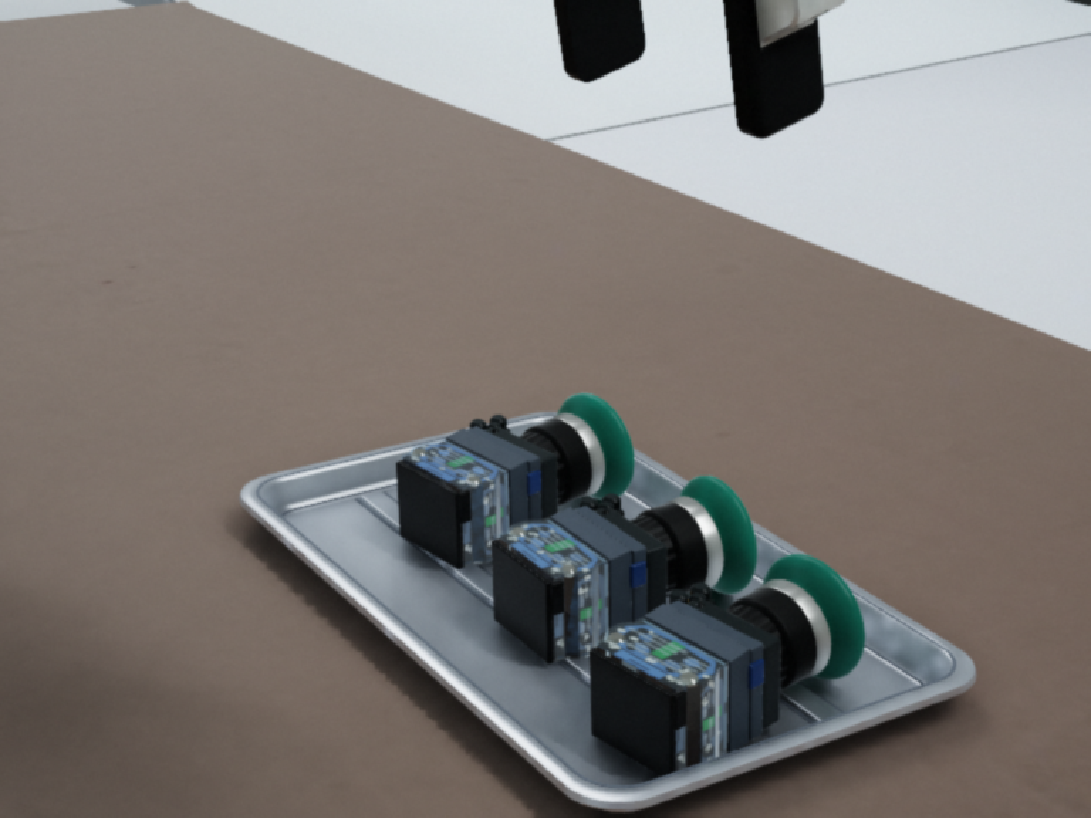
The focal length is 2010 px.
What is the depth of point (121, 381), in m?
0.824
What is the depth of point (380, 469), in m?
0.729
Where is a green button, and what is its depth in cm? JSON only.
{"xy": [571, 463], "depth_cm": 69.3}
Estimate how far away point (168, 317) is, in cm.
89.4
